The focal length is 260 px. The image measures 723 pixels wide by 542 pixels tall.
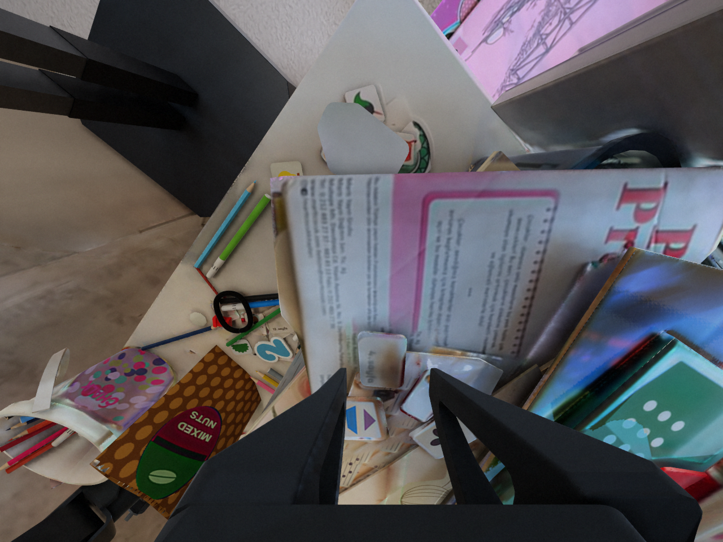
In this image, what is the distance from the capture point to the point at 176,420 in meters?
0.34

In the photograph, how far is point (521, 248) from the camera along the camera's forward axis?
0.12 m

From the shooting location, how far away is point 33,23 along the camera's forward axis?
1.585ft

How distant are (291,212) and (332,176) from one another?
0.077 ft

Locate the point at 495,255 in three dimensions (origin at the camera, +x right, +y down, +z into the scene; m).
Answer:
(0.063, -0.007, 0.120)

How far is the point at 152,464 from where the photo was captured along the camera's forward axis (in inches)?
12.11

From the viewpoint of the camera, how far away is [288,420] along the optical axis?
0.206 ft

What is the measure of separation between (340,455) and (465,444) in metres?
0.05

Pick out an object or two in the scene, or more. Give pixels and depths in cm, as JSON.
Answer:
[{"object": "nut bag", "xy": [192, 422], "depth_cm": 36.0}, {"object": "white card", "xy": [391, 353], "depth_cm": 12.9}]

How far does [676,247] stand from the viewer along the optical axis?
0.396ft

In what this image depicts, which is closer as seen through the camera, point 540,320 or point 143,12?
point 540,320

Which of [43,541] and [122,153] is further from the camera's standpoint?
[122,153]

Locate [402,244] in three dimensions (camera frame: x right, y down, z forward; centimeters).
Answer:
(1.9, -1.2, 11.8)

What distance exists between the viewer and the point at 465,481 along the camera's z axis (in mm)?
85

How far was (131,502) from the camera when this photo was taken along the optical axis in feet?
1.29

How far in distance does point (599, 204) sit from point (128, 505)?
2.165 feet

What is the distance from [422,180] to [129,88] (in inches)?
36.13

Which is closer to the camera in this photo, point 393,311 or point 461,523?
point 461,523
